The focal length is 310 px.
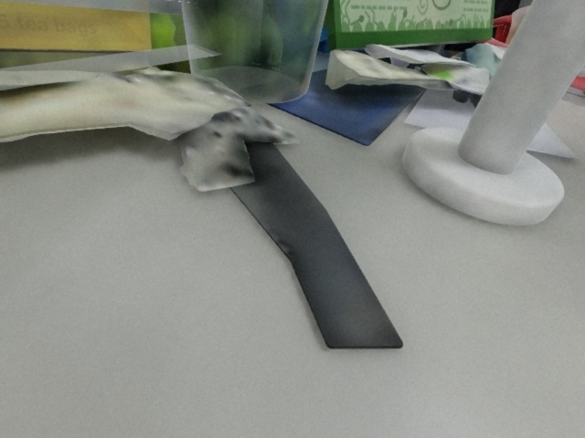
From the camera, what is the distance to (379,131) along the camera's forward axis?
182 millimetres

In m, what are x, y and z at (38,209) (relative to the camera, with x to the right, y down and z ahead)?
(-0.084, -0.003, 0.101)

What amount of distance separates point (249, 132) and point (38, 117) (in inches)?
3.13

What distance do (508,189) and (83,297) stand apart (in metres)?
0.157

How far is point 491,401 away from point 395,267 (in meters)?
0.042

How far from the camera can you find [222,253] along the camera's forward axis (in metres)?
0.098

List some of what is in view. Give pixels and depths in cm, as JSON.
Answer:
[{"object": "mottled grey scrap", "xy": [227, 153], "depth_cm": 12.9}, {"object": "white desk fan", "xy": [500, 167], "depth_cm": 13.6}, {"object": "dark grey strip", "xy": [281, 206], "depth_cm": 11.7}, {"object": "cream elongated scrap", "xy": [192, 94], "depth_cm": 16.2}, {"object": "cream wrapper", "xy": [356, 63], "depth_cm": 20.1}, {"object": "white sachet", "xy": [418, 57], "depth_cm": 22.2}]

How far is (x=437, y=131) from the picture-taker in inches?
6.56

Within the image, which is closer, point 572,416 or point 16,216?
point 572,416

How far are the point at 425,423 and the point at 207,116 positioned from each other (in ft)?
0.443

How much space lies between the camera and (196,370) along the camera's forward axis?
0.071 m

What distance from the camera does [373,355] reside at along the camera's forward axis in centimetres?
7.9

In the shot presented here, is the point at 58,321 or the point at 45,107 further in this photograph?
the point at 45,107

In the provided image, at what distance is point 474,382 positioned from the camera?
7.8 cm

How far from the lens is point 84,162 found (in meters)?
0.124

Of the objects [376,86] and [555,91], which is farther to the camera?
[376,86]

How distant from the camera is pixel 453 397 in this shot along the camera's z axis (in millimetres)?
74

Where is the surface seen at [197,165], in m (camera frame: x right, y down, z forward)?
(-0.038, -0.021, 0.123)
